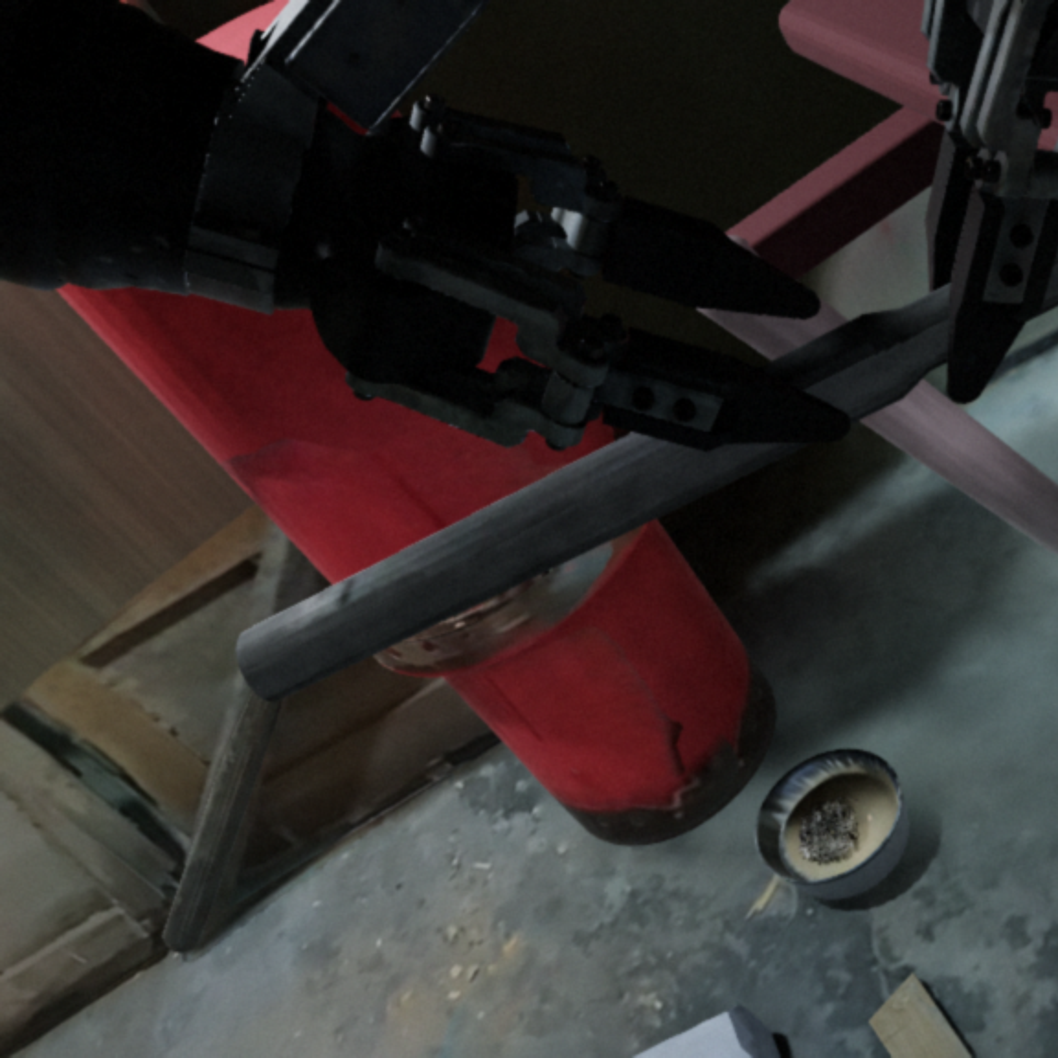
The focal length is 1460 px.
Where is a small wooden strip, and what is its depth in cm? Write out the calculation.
Pixel: (908, 1031)
Edges: (889, 1052), (944, 1014)
Size in the image = sqrt((944 - 889)^2 + (1052 - 1014)^2) = 67 px
Physical size ≈ 3.7 cm
Distance from the camera = focal length * physical size / size in the image = 1460 * 3.7 / 67 = 80.6 cm
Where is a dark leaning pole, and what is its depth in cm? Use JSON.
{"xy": [241, 744], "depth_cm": 110.3}
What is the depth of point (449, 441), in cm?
79.4
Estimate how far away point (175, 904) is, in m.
1.154
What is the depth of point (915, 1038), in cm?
80.4
